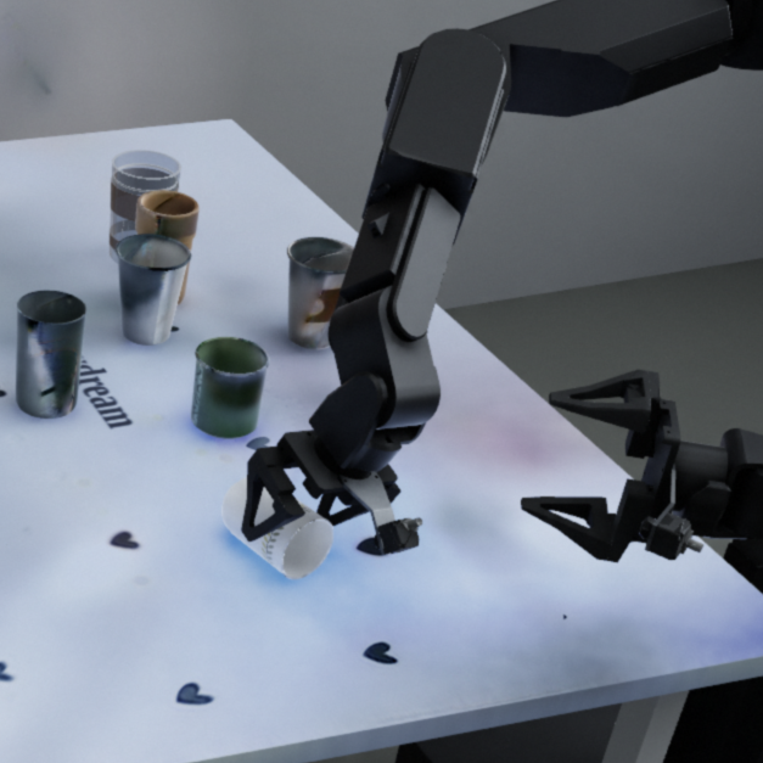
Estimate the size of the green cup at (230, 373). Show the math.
Real size ≈ 10.6 cm
Opposite edges: (226, 439), (233, 337)
Size in pixels = √((233 − 226)² + (439 − 337)²) = 102 px
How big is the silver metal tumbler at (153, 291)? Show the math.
Real size ≈ 12.2 cm
Opposite edges: (153, 233), (153, 345)
Size in pixels = 345 − 233 = 112 px
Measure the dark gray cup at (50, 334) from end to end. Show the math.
Real size ≈ 12.9 cm
Opposite edges: (47, 418), (52, 290)
Size in pixels = √((52 − 47)² + (418 − 290)²) = 128 px
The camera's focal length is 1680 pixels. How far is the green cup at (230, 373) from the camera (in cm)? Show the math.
Distance from the camera = focal length × real size / size in pixels = 1680 × 10.6 / 102 = 174.6 cm
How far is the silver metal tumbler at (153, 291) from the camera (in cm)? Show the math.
Distance from the camera = focal length × real size / size in pixels = 1680 × 12.2 / 112 = 183.0 cm
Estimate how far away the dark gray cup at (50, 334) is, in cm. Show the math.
Distance from the camera = focal length × real size / size in pixels = 1680 × 12.9 / 128 = 169.3 cm
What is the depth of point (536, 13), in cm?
153.7
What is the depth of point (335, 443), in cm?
141.3
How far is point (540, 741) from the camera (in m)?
2.145
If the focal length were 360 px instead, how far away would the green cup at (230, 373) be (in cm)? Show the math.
Distance from the camera = focal length × real size / size in pixels = 360 × 10.6 / 102 = 37.4 cm
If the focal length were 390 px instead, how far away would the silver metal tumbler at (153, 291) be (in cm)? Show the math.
Distance from the camera = focal length × real size / size in pixels = 390 × 12.2 / 112 = 42.5 cm
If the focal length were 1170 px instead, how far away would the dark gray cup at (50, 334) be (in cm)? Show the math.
Distance from the camera = focal length × real size / size in pixels = 1170 × 12.9 / 128 = 117.9 cm
